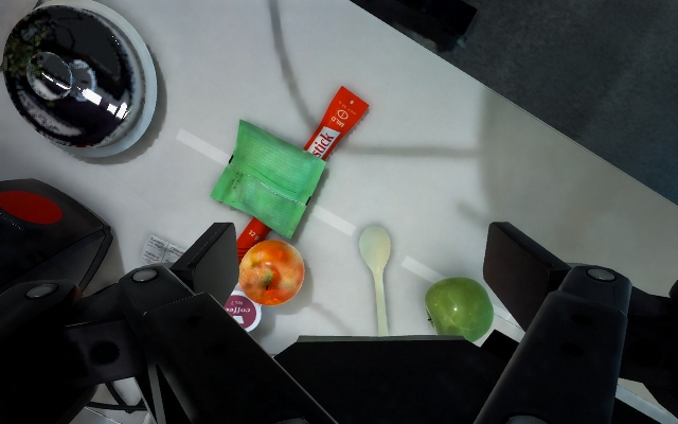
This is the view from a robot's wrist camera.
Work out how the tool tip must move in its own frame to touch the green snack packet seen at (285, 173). It's 6.3 centimetres left, 2.6 centimetres down and 24.1 centimetres forward.
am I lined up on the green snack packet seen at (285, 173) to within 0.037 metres nope
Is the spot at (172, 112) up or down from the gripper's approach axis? To aim directly at the spot at (172, 112), the end effector must shift, in its own frame, up.
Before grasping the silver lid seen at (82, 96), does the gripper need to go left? yep
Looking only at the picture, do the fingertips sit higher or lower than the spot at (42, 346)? In the picture, the fingertips appear higher than the spot at (42, 346).
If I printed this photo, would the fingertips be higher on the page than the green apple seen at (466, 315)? Yep.
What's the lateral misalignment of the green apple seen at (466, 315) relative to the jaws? 11.5 centimetres right, roughly.
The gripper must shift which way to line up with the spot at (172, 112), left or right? I'm going with left.
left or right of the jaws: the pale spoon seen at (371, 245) For the pale spoon seen at (371, 245), it's right.
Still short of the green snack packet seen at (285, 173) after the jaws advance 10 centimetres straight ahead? yep
